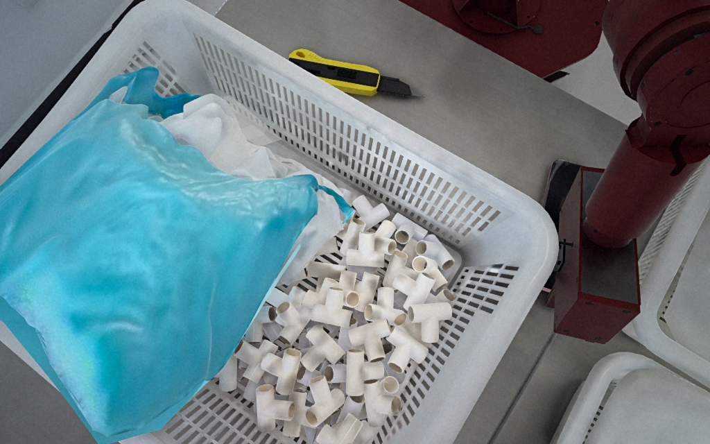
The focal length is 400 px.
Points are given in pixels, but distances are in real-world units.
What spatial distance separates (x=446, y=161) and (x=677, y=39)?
0.589 feet

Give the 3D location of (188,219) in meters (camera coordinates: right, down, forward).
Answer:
(-0.125, -0.002, 0.299)

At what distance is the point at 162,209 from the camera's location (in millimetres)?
297

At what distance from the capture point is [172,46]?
45.7cm

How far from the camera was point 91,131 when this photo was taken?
0.321 m

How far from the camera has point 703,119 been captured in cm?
23.2

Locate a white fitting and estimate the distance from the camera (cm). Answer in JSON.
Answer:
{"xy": [369, 256], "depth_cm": 45.2}

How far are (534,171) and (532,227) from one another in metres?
0.178

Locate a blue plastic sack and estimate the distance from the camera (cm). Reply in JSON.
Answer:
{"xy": [107, 200], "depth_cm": 29.7}

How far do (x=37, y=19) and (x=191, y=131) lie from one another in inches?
50.42

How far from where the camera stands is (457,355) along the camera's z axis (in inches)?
14.30

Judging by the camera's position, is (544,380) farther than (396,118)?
No

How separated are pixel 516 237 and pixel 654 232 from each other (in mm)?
230

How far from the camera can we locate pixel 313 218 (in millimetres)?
407

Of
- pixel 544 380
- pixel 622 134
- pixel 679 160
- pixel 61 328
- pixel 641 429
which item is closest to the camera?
pixel 679 160

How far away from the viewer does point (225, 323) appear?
1.110 ft

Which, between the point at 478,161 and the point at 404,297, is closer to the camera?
the point at 404,297

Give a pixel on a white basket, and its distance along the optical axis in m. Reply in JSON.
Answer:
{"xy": [148, 21], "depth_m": 0.425}

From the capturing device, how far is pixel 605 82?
1.330 meters

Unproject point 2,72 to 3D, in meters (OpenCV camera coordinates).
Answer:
(-1.045, -0.443, 1.185)
